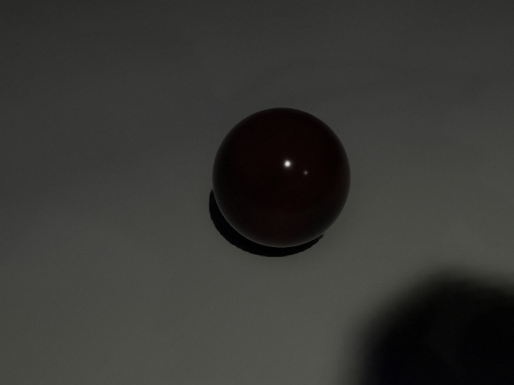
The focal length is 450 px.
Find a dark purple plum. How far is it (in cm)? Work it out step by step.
Position in the image: (287, 167)
Opposite edges: (281, 107), (281, 246)
Size in the image = 246 - 107 = 139 px
True size ~ 4.8 cm
Distance from the camera = focal length * true size / size in the image = 450 * 4.8 / 139 = 15.5 cm
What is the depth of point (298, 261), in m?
0.172
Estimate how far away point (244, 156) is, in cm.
14.7
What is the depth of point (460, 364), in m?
0.144
